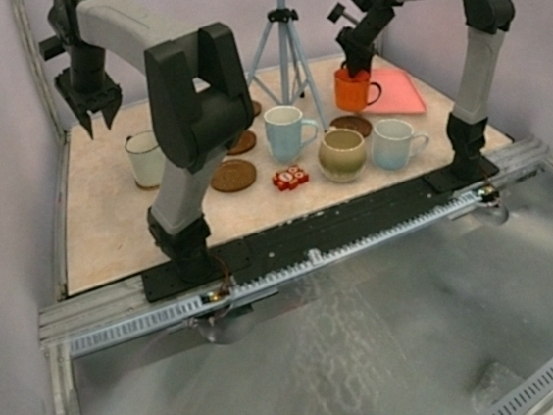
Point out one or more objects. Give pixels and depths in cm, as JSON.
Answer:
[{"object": "orange cup", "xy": [352, 96], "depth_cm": 92.8}]

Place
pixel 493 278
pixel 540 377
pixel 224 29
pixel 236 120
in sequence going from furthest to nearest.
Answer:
pixel 493 278
pixel 540 377
pixel 236 120
pixel 224 29

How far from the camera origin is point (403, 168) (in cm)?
87.7

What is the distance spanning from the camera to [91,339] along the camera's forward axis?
59.6cm

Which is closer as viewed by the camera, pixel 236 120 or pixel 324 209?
pixel 236 120

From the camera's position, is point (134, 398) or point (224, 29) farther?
point (134, 398)

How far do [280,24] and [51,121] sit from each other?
2.584 feet

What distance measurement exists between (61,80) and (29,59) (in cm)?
61.7

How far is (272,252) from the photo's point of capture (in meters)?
0.703

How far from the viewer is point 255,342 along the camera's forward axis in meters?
0.587

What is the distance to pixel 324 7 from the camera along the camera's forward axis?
1295 millimetres

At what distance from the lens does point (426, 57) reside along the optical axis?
4.103ft

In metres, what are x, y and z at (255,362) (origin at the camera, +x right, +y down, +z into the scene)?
(-0.033, 0.227, 0.562)

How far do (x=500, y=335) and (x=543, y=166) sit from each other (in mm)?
554

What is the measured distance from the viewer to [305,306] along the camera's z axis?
63.0 centimetres

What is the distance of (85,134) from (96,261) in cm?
55.1

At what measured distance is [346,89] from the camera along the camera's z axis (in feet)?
3.017

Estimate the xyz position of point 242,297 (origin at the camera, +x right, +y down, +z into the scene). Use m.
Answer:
(-0.056, 0.147, 0.647)
